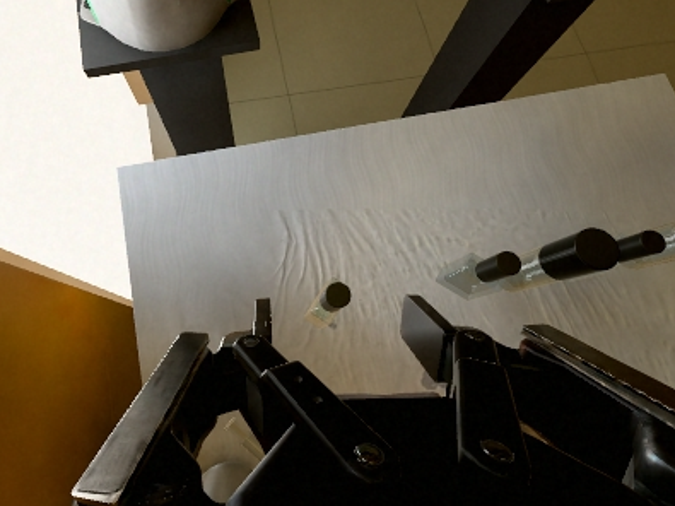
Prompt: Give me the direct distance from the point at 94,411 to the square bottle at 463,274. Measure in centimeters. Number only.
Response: 37.9

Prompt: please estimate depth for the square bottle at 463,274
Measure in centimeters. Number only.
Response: 32.4

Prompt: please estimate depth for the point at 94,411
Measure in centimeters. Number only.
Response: 31.4

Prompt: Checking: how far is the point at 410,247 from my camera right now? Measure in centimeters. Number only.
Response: 37.1

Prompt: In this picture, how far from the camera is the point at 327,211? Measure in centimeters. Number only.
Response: 36.4

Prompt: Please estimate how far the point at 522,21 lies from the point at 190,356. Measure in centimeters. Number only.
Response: 68.9

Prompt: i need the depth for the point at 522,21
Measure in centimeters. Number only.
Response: 59.9

